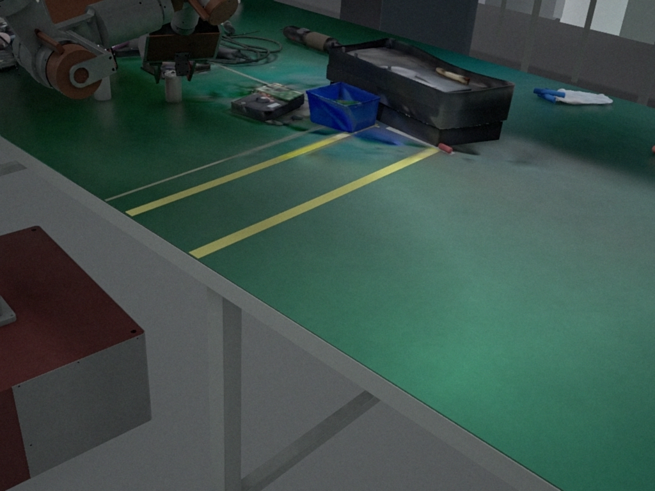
1. Tell me the distance between the cylinder @ column 169, row 77 and the blue plastic bin @ column 322, row 114.
0.34 m or so.
2. Find the depth of the blue plastic bin @ column 322, row 114.
I'd estimate 1.51 m.
3. Say how far the point at column 647, row 259 is from the black tray @ column 332, row 74.
roughly 0.80 m
4. Depth reading at the black tray @ column 332, row 74?
About 1.63 m.
5. Depth ordering question: the point at column 384, row 61 in front of the point at column 357, row 337 relative to the camera? (yes/no)
No
